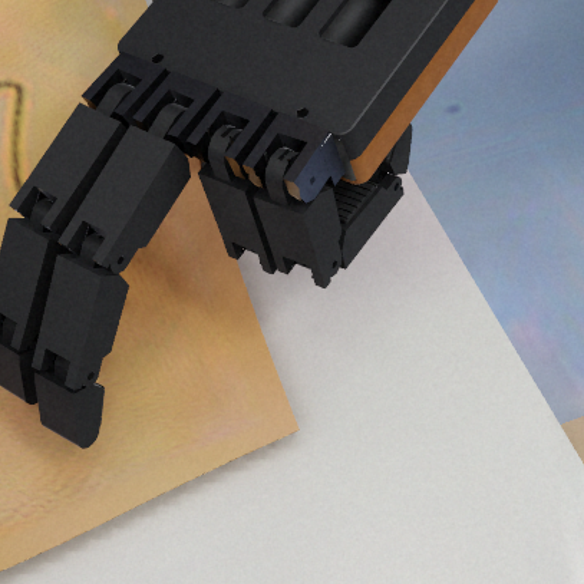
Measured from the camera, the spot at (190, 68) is 592 millimetres away.
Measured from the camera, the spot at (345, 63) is 570 millimetres away.
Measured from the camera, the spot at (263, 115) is 564 millimetres away.
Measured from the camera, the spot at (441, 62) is 590 millimetres away.
